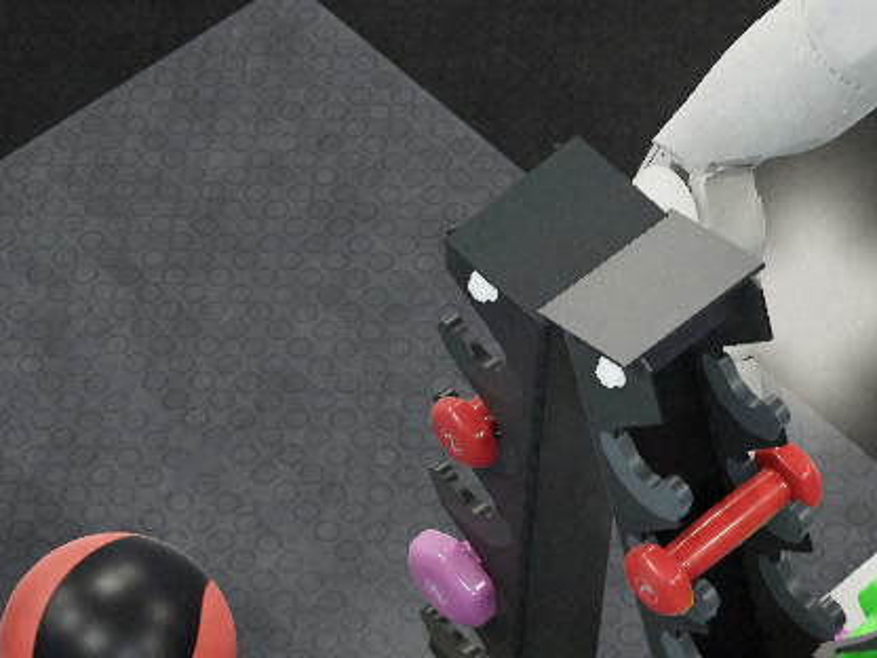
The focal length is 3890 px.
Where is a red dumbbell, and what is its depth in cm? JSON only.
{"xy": [800, 477], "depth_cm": 256.1}
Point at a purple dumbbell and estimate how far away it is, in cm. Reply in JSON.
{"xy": [439, 564], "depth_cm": 276.3}
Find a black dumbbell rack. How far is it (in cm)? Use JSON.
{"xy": [612, 340], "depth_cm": 239.6}
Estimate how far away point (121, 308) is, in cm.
411.0
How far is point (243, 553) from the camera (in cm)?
391.0
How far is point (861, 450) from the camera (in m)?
3.959
